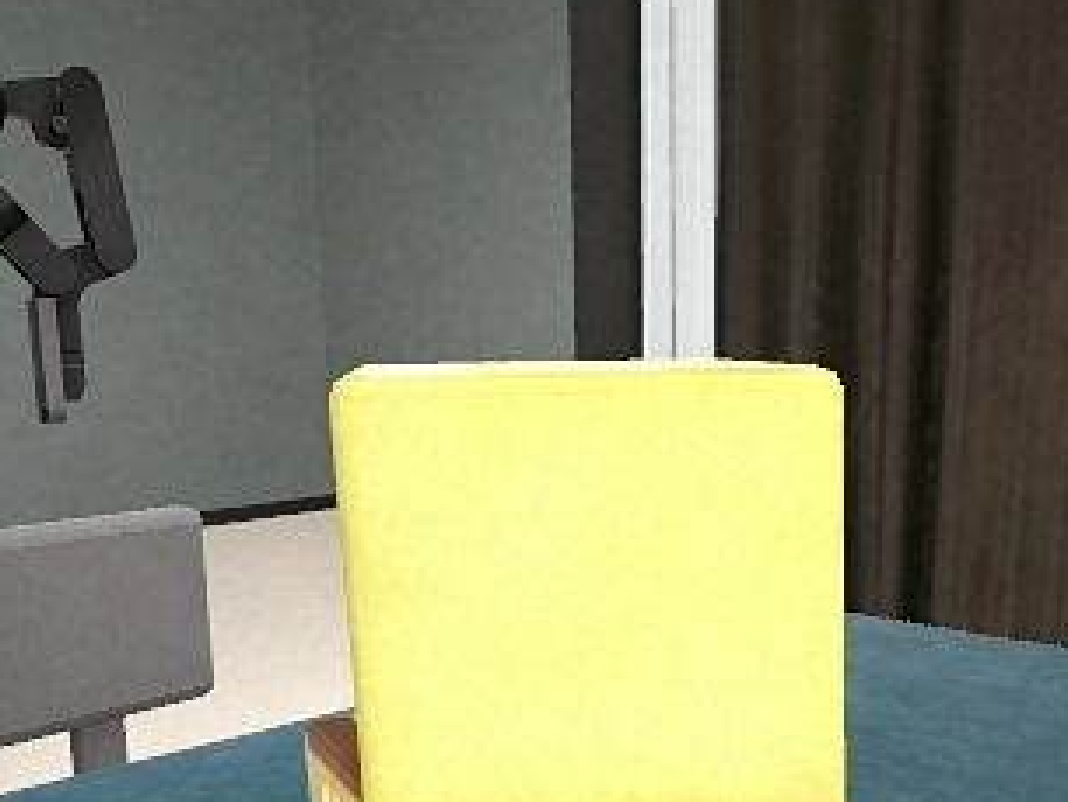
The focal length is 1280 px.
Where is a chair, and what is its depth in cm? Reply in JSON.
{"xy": [110, 639], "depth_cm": 123.7}
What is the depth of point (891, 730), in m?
0.637
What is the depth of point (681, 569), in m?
0.181
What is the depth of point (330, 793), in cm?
24.4
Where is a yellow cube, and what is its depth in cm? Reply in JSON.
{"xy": [663, 516], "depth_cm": 18.0}
